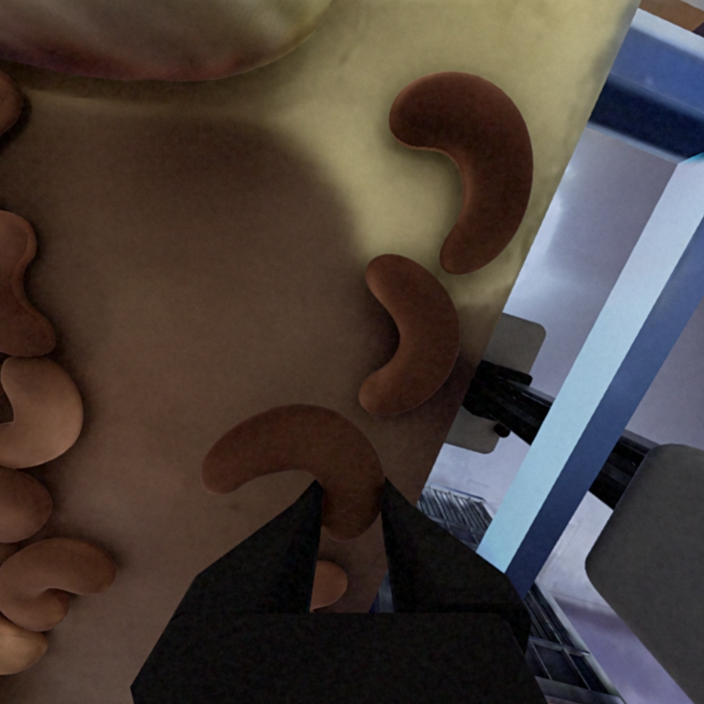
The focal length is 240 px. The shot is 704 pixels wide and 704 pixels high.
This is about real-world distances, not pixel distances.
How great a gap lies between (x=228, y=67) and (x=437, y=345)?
167 millimetres

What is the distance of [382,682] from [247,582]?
0.032m

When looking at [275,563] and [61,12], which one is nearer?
[275,563]

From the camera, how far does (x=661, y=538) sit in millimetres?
198

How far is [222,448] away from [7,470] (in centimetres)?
17.0

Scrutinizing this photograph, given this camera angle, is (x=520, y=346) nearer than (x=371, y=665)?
No

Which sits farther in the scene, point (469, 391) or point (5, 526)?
point (469, 391)

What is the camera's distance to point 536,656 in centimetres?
53.9

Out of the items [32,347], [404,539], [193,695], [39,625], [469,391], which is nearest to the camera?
[193,695]

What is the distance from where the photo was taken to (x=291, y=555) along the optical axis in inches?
2.72

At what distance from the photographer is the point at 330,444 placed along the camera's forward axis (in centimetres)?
10.6

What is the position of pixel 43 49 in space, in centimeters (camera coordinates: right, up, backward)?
(-13.3, 13.1, -10.3)

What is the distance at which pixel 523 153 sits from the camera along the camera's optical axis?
12.0 cm

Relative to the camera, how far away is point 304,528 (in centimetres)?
8.4

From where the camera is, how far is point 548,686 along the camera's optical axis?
1.604 feet

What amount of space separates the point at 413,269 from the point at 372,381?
0.224 ft

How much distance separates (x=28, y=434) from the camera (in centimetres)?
14.7

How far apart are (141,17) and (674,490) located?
44.0 centimetres

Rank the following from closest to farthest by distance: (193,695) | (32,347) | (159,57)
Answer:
(193,695) → (159,57) → (32,347)

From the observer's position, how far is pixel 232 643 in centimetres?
4.5

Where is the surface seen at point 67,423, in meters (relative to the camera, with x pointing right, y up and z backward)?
(-0.182, -0.046, -0.152)

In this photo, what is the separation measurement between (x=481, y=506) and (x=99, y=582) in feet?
3.984

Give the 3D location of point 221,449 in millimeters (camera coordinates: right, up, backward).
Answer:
(-60, -45, -109)
